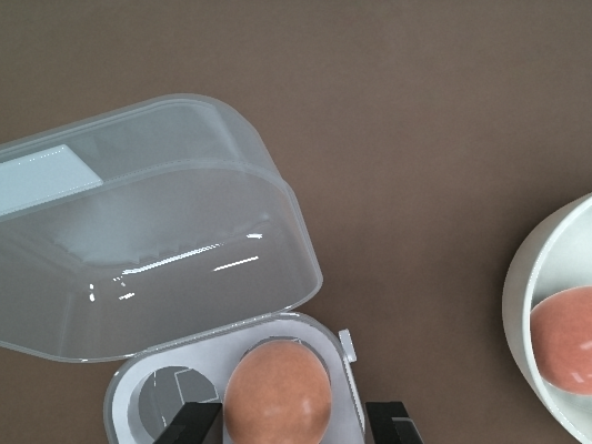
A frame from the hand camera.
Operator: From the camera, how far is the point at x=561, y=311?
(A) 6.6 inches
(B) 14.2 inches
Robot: (A)
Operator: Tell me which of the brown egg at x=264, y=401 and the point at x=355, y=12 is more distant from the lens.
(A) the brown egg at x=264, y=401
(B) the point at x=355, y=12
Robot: (B)
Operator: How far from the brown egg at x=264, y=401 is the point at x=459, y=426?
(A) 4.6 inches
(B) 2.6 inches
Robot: (A)
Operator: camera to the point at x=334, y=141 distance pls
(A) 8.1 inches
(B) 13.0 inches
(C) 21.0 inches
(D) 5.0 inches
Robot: (A)
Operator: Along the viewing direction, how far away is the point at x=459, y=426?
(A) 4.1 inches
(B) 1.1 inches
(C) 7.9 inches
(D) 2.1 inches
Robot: (C)
